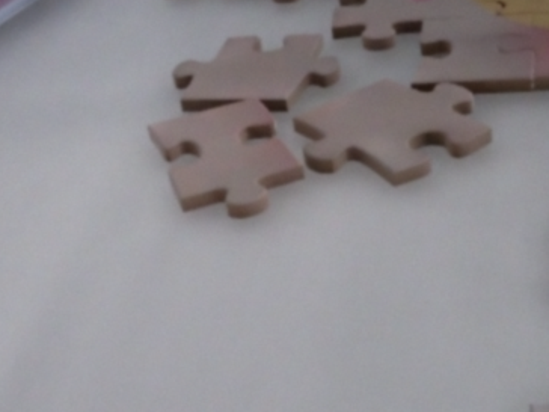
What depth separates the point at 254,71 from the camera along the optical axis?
154 millimetres

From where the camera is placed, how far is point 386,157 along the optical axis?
0.422ft

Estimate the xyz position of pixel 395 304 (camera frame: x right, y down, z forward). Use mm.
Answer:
(12, 10, 109)

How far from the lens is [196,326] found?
0.111 metres

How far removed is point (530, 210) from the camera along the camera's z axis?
0.120 meters

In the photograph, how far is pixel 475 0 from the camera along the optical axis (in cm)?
16.4

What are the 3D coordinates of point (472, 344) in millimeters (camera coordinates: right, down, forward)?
(19, 13, 102)

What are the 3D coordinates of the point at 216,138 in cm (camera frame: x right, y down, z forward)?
(-0.7, -0.9, 13.9)

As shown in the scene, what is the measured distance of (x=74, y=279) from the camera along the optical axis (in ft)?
0.398

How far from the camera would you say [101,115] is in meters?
0.156

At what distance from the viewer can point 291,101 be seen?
0.147 m

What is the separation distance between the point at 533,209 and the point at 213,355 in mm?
40

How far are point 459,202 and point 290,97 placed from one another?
0.110 feet

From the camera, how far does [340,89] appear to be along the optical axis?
151 millimetres
